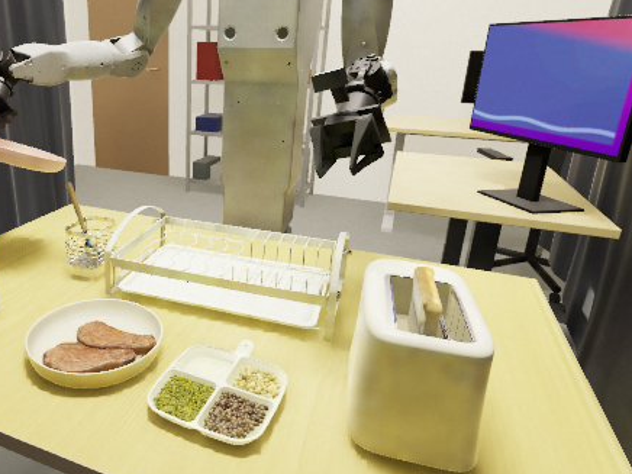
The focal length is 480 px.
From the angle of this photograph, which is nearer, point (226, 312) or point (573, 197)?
point (226, 312)

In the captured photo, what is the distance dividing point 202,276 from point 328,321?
22.1 cm

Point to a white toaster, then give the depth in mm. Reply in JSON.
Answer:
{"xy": [390, 402], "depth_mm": 591}

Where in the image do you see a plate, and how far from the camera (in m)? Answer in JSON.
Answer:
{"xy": [48, 328], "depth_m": 0.729}

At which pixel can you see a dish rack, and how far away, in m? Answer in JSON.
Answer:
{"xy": [335, 283], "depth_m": 0.816}

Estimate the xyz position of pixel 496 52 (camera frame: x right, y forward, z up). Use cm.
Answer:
(58.1, 178.6, 61.6)

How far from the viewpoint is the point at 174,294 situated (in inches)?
34.98

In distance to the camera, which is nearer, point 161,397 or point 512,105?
point 161,397

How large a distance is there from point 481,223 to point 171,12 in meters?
1.150

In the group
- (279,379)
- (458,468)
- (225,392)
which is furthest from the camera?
(279,379)

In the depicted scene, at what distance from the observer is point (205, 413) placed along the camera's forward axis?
616 mm

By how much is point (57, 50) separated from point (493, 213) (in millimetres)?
1325

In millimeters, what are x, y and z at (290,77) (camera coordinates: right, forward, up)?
(-58, 1134, 371)

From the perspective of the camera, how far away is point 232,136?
1212 millimetres

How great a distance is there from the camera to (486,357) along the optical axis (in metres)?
0.569

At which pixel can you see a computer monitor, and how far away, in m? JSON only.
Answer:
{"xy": [567, 102], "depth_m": 1.577}

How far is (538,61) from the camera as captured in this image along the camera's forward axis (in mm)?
1647

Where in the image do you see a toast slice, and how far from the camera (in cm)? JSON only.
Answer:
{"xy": [422, 318], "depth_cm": 60.8}

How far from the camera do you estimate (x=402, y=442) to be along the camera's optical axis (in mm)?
607

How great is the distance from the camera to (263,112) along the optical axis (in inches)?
46.49

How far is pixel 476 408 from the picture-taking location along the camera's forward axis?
591mm

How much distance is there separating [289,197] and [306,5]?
18.65 inches

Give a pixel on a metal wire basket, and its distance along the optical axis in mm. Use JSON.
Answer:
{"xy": [83, 270], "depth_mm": 918}
